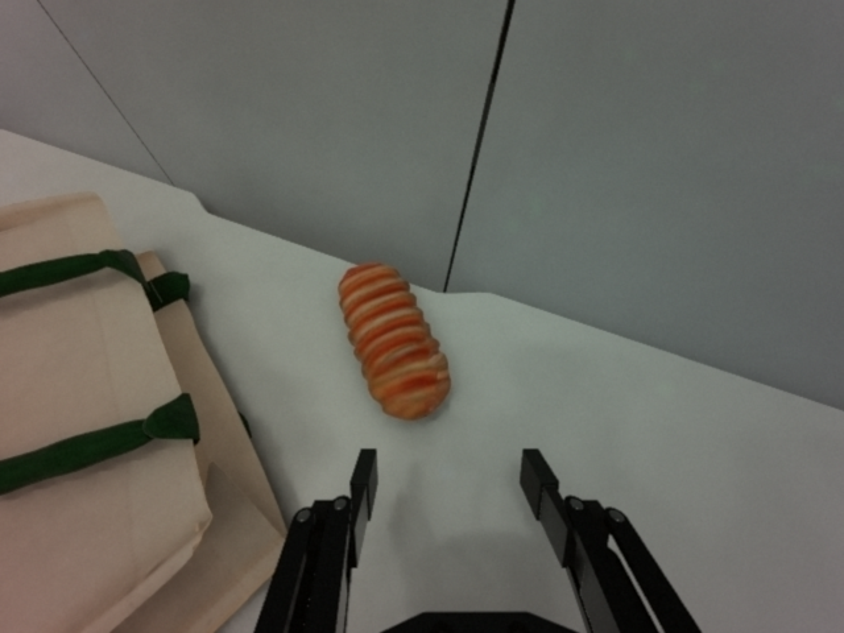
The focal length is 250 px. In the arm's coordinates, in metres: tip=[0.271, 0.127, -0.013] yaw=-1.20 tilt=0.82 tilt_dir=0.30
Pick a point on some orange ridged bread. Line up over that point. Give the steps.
Orange ridged bread: pixel (406, 347)
Where the gripper would land: (430, 475)
Gap right in the picture ~ -0.020 m
Gap up in the picture ~ 0.078 m
Picture right, in the arm's axes = (cos(yaw), sin(yaw)) = (cos(-1.20), sin(-1.20)) = (0.362, -0.932)
Picture up, in the arm's axes = (-sin(yaw), cos(yaw)) = (0.932, 0.362)
Move = gap right * picture right + gap up * picture up = -0.020 * (0.362, -0.932) + 0.078 * (0.932, 0.362) = (0.065, 0.047) m
Goal = tip + move = (0.271, 0.127) + (0.065, 0.047) = (0.336, 0.174) m
Distance to move = sqrt(0.065**2 + 0.047**2) = 0.080 m
Lined up already (within 0.02 m)? 0.080 >= 0.02, so no
